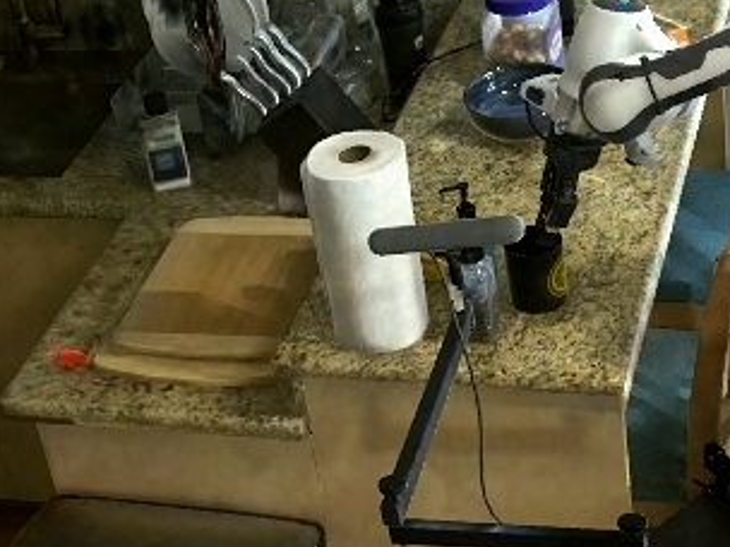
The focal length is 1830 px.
Operator: In three-dimensional space, how far apart are the cutting board at x=174, y=373 and the clear jar at x=543, y=34 in meters?
Robot: 0.86 meters.
Operator: Tell me the distance from the viewpoint to the white paper towel roll at x=356, y=281. In meters, please.
Robot: 2.48 meters.
Operator: I'd like the distance from the camera to the cutting board at x=174, y=373. In meters, please.
Robot: 2.74 meters.
Operator: The surface at x=178, y=289 is how far from the camera in meters?
Robot: 2.91 meters.
Operator: How far does the clear jar at x=543, y=34 lie from the point of view of this shot in meters?
Robot: 3.05 meters.
Operator: Depth of the surface at x=313, y=193 from the viewer in meters?
Robot: 2.45 meters.
Operator: Give me the range from the camera to the surface at x=723, y=493. In meters, please.
Robot: 2.54 meters.
